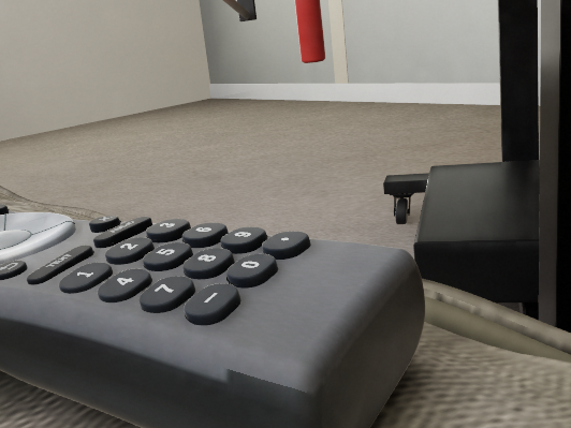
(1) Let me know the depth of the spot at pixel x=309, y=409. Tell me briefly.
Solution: I'd estimate 0.093 m.
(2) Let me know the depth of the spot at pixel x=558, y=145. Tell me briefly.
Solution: I'd estimate 0.429 m.
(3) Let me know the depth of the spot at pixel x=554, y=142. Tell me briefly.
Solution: I'd estimate 0.438 m.
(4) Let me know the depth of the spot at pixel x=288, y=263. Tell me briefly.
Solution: I'd estimate 0.126 m.
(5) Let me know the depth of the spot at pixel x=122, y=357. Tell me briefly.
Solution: I'd estimate 0.111 m.
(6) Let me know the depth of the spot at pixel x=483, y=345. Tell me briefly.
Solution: I'd estimate 0.158 m.
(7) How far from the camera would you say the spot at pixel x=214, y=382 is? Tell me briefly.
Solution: That's 0.100 m.
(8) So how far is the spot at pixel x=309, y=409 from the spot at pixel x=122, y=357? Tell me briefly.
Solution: Around 0.036 m, point to point.
